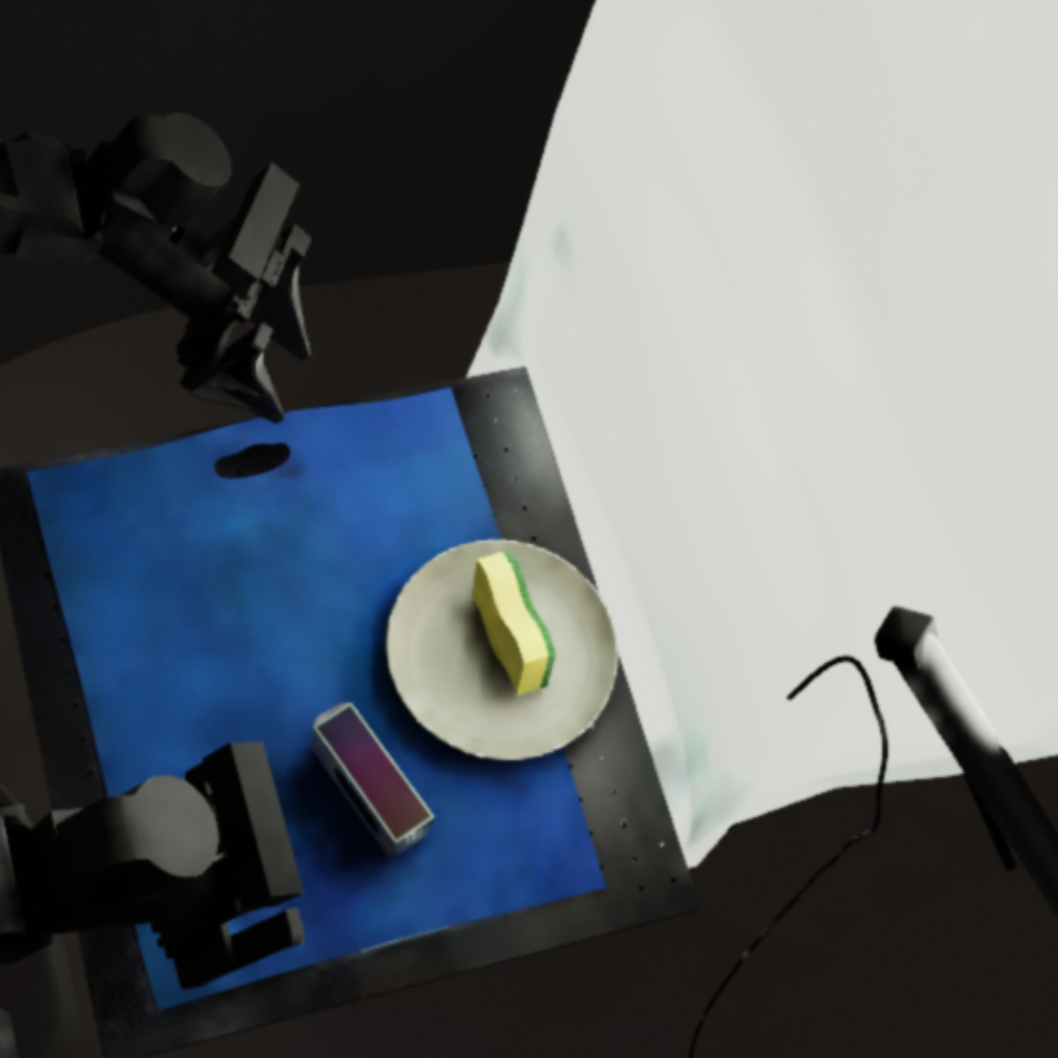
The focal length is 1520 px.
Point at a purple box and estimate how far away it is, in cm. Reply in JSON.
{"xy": [386, 806], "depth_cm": 119.9}
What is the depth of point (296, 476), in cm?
134.8
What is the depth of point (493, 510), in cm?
136.0
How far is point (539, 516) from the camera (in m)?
1.363
